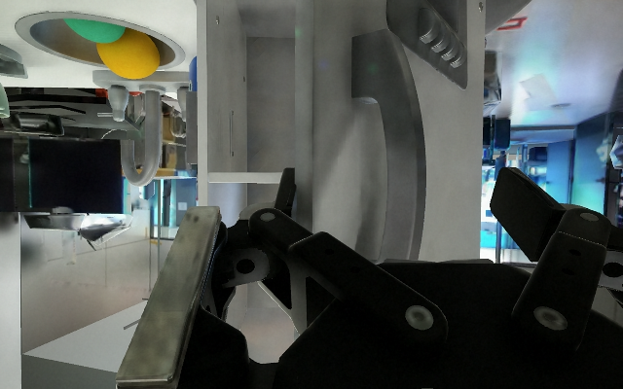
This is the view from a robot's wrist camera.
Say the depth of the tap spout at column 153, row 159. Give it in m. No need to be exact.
0.52
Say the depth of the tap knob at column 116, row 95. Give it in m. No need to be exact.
0.50
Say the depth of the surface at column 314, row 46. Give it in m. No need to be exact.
0.13
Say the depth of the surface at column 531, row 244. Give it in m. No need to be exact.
0.13
